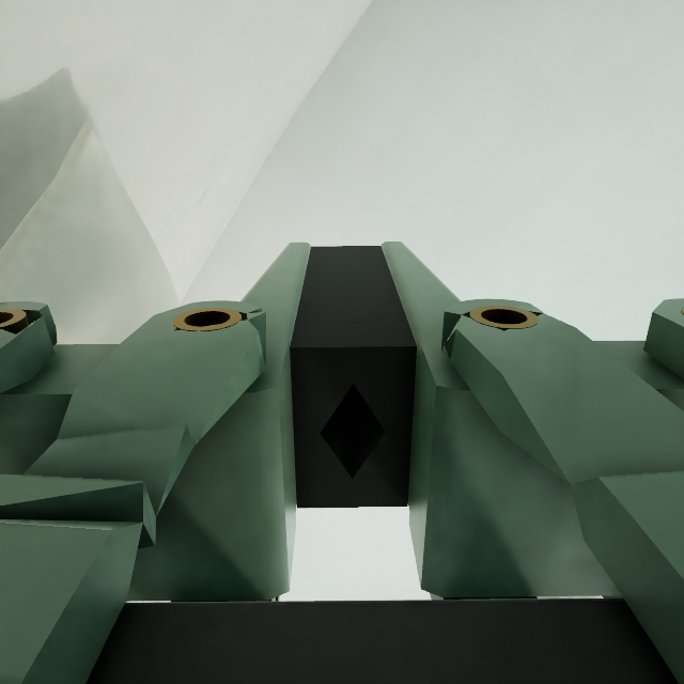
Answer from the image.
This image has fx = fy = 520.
Q1. Quick one: depth of the point at [641, 75]? Tell me briefly.
A1. The point at [641, 75] sits about 53.4 cm away.

Q2. nearer the camera? the point at [407, 577] or the point at [471, 31]
Tell me briefly.
A2. That's the point at [471, 31].

Q3. Is the point at [110, 150] further away from the camera than the point at [293, 654]? Reply YES or NO.
A3. YES

Q4. I'm checking: the point at [361, 55] further than 100 cm from the camera? Reply YES or NO.
A4. NO

Q5. If I'm looking through this camera, how far away is the point at [682, 21]? Tell me briefly.
A5. About 50.5 cm.

Q6. Work out how far the point at [361, 55] is from the point at [110, 150]. Tell me briefly.
A6. Estimated: 38.8 cm.

Q7. Distance from the point at [641, 75] to the point at [471, 31]? Tell me briefly.
A7. The distance is about 18.0 cm.

